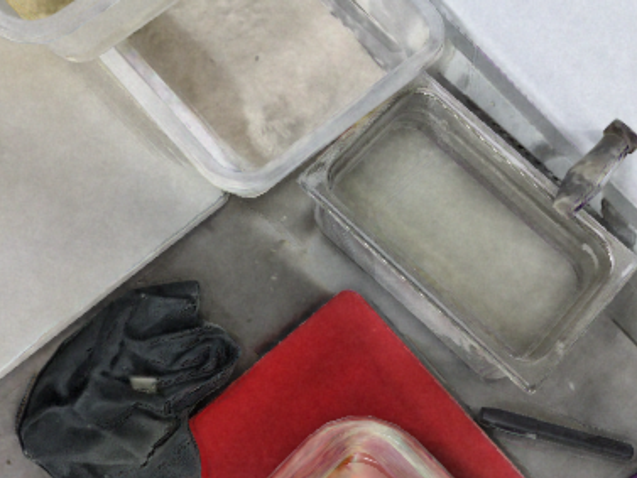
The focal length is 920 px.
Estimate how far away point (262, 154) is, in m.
0.81
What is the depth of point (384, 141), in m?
0.84
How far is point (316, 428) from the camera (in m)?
0.78
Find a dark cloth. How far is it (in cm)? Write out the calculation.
Location: (124, 357)
Edge pixels: (50, 358), (195, 404)
Size in pixels = sqrt((195 - 50)**2 + (404 - 358)**2) = 152 px
Actual size ~ 13.0 cm
Distance = focal length * actual size / size in pixels = 920 * 13.0 / 152 = 78.7 cm
